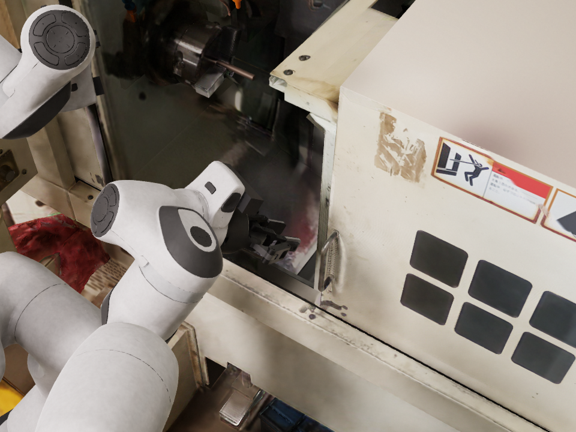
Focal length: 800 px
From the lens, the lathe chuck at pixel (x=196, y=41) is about 155.3 cm away.
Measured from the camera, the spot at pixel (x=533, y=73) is 104.7 cm away.
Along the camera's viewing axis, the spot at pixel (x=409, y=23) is 110.7 cm out.
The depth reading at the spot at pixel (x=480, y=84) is 103.2 cm.
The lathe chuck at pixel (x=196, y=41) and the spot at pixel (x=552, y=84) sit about 75.5 cm from each other.
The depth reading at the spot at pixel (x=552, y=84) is 103.4 cm.
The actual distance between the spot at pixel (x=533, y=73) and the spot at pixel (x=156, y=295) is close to 56.6 cm.
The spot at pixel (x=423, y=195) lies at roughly 108.1 cm from the camera.
